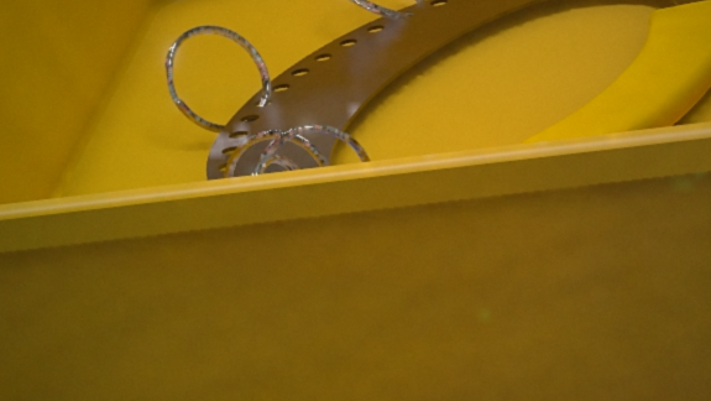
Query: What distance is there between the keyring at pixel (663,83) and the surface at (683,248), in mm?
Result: 139
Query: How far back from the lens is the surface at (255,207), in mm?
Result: 493
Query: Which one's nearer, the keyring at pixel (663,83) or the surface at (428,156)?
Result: surface at (428,156)
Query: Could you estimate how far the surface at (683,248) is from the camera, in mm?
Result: 494
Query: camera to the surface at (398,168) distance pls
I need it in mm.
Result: 489
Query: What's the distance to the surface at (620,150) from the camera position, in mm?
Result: 483
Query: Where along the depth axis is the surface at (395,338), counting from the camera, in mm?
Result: 507
